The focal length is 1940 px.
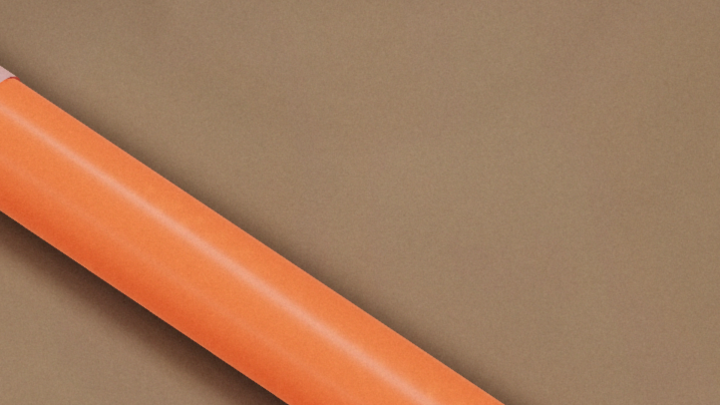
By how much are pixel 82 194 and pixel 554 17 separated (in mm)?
75

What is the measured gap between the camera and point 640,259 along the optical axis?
0.25 metres

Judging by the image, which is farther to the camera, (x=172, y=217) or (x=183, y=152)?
(x=183, y=152)

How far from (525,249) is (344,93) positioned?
3.1 cm

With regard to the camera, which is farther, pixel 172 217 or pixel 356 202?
pixel 356 202

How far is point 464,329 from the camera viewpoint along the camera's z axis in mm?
242

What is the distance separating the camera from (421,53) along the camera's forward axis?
25.9cm

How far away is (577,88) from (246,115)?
0.04m

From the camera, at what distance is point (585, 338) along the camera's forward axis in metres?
0.24

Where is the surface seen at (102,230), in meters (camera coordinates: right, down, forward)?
(-0.030, 0.003, 0.226)

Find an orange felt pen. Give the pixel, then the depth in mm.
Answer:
[165,229], 226 mm

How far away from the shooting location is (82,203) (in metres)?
0.23

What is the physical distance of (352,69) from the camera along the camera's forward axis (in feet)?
0.84

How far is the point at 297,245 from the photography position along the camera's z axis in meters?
0.24

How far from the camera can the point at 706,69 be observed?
26.6cm

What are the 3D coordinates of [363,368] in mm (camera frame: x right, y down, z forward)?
(0, 19, 222)

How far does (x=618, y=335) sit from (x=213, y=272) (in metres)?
0.06
